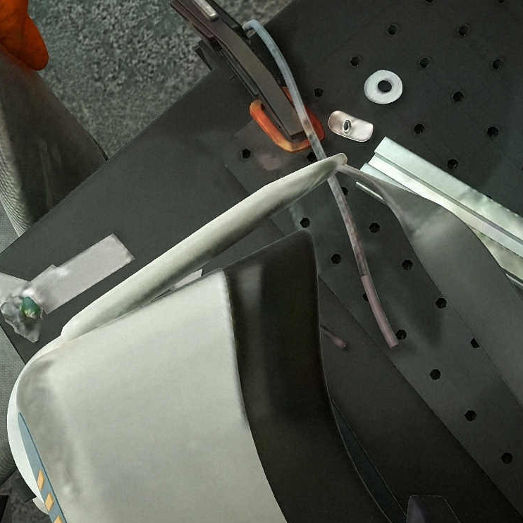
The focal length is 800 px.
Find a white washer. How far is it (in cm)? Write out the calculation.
Location: (383, 75)
Opposite edges: (365, 83), (402, 90)
Span in pixels = √((402 − 365)² + (90 − 83)²) = 38 px
True span ≈ 2.0 cm
Depth = focal length × true span / span in pixels = 800 × 2.0 / 38 = 42.1 cm
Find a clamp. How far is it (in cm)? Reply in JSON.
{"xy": [218, 28], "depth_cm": 42.4}
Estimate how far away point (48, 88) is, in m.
0.67
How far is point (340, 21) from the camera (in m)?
0.45
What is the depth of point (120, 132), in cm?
132.0
